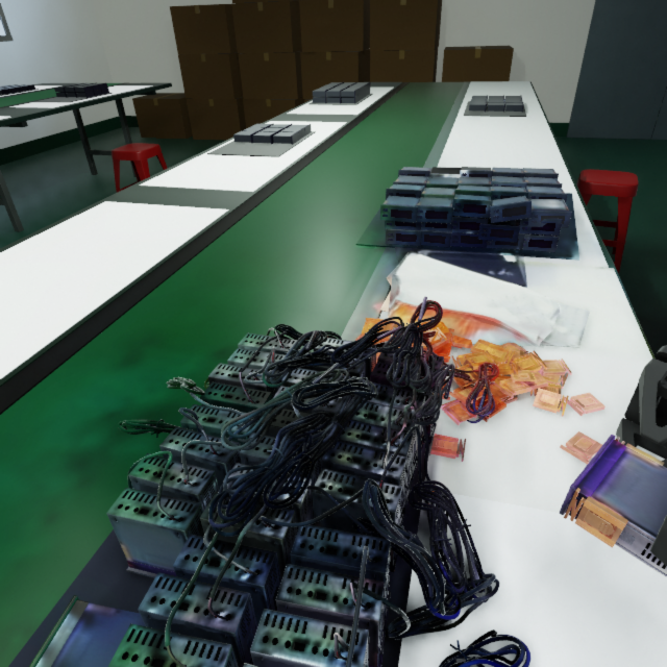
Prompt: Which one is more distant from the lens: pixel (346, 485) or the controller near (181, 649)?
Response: Pixel (346, 485).

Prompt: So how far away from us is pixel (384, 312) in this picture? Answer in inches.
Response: 32.5 inches.

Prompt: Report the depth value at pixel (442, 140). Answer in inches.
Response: 75.6 inches.

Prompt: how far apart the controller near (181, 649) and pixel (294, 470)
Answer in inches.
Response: 5.5 inches.

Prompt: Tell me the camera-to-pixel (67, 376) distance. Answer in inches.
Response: 27.7 inches.

